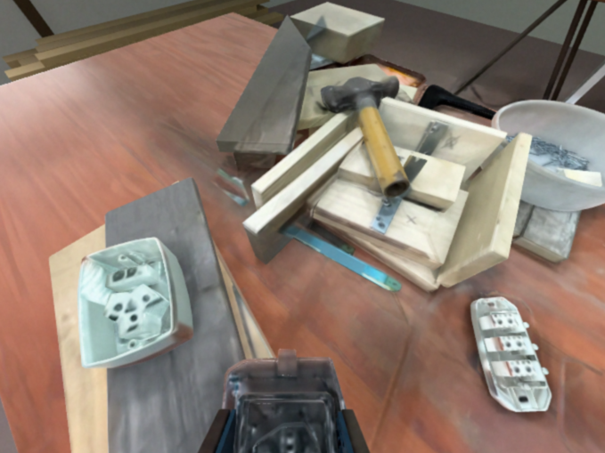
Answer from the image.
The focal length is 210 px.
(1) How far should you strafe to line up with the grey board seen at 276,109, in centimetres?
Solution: Left by 2.0 centimetres.
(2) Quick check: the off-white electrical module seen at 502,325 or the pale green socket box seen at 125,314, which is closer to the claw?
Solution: The pale green socket box.
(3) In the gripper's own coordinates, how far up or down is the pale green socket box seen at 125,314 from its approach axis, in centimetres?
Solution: Up by 4.6 centimetres.
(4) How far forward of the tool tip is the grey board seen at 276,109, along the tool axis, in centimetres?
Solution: 19.1 centimetres.
